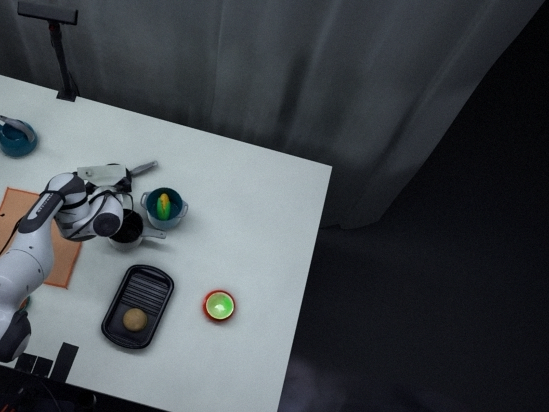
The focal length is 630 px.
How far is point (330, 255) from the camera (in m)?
2.881
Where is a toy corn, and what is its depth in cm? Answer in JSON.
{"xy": [163, 209], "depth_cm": 197.0}
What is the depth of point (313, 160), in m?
2.358
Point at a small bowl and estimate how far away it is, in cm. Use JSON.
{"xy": [221, 308], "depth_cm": 191.7}
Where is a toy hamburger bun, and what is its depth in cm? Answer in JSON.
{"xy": [131, 317], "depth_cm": 185.4}
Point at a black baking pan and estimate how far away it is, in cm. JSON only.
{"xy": [152, 282], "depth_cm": 192.8}
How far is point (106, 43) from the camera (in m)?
1.996
